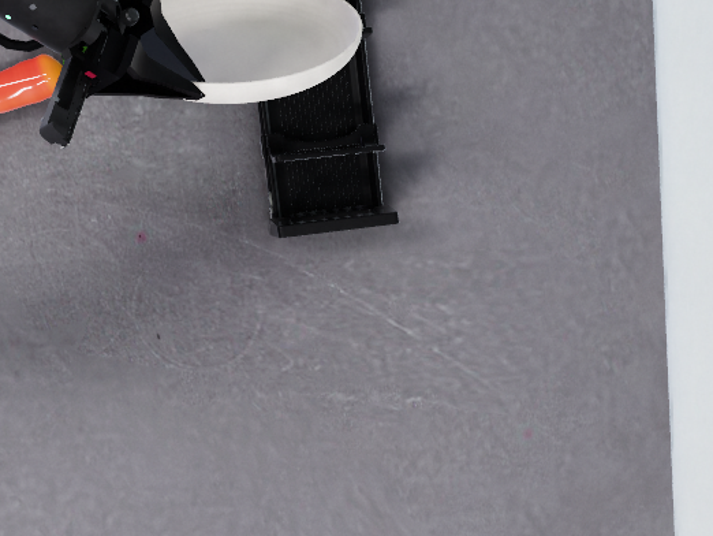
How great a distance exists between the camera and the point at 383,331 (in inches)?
34.26

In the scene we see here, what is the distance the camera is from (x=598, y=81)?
0.890 m

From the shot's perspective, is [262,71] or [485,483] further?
[485,483]

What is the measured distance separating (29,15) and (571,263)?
1.975 feet

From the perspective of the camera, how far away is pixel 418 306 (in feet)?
2.870

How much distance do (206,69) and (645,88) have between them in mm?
491

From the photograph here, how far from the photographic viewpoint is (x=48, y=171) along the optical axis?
0.799 m

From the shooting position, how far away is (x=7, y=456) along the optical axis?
0.813 m

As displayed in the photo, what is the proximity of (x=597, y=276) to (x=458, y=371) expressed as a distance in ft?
0.598

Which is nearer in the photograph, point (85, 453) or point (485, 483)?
point (85, 453)

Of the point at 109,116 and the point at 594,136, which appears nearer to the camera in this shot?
the point at 109,116

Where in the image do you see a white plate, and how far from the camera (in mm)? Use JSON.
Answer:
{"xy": [245, 41], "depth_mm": 692}

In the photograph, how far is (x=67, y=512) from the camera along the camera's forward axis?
32.58 inches

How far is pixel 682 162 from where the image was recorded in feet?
2.890

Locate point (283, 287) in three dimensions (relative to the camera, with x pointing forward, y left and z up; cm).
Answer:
(84.8, 7.3, -2.0)

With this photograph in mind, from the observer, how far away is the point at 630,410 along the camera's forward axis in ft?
3.045

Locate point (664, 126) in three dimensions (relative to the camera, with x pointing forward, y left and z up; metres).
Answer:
(0.908, -0.330, 0.151)

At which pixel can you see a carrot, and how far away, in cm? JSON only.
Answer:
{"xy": [2, 92], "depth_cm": 75.5}

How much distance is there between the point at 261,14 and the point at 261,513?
48.8cm
